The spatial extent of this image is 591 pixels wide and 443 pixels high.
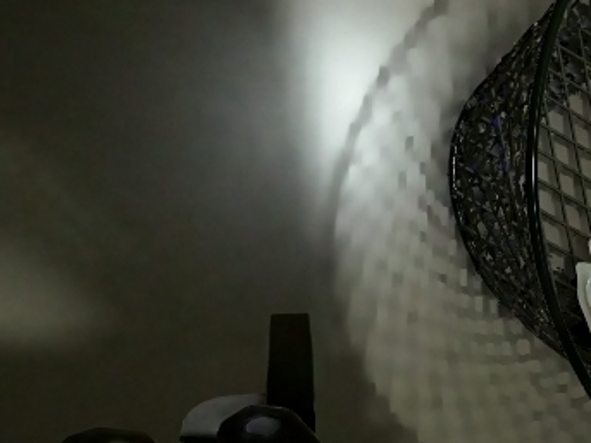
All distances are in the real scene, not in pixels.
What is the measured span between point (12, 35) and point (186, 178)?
6.7 centimetres

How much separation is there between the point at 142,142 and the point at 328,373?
3.70 inches

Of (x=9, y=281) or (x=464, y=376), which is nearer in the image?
(x=9, y=281)

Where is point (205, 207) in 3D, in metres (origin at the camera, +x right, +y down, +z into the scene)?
(-0.028, -0.004, 0.288)

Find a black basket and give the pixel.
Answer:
[550, 24]

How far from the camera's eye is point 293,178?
293 millimetres

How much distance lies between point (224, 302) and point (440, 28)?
114 mm

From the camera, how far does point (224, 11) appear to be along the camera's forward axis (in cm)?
28.9

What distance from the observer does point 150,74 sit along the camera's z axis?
0.286m

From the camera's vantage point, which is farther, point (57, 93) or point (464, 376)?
point (464, 376)

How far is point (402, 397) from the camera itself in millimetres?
299

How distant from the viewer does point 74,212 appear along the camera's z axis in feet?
0.924

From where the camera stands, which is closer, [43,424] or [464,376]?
[43,424]

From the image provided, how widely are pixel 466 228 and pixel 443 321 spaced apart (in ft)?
0.104

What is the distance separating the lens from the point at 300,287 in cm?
29.3

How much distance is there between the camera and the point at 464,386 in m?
0.303

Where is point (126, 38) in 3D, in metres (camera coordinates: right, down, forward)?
(-0.052, -0.056, 0.284)

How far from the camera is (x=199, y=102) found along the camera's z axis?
28.8 cm
